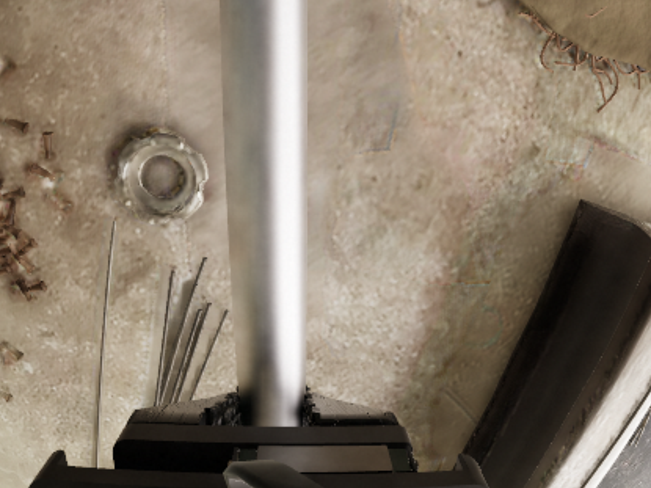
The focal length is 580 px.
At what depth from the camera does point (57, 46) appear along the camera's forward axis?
21.1cm

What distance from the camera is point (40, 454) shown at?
0.295 metres

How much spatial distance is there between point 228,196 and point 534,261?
163mm

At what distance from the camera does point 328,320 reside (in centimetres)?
27.0

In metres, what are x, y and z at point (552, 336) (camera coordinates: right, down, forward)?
(0.114, 0.044, 0.272)

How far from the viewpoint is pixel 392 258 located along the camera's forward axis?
0.259 m

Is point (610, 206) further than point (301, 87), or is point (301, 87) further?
point (610, 206)

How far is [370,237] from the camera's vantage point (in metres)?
0.254

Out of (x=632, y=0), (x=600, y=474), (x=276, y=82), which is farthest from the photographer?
(x=600, y=474)

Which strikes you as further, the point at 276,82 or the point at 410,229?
the point at 410,229

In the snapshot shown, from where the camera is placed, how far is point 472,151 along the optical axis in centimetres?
24.1

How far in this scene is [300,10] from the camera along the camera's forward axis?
14.3 cm

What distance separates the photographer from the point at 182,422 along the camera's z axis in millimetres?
131

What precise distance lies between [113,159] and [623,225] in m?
0.230

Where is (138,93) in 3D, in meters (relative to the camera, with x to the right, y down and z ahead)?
(-0.075, -0.062, 0.221)

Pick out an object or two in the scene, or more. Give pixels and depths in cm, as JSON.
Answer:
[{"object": "silver ring", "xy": [138, 154], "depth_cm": 22.8}, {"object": "grey metal bar", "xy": [640, 303], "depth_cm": 21.7}]

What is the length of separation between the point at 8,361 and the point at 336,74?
0.714 ft

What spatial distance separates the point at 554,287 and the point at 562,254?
17mm
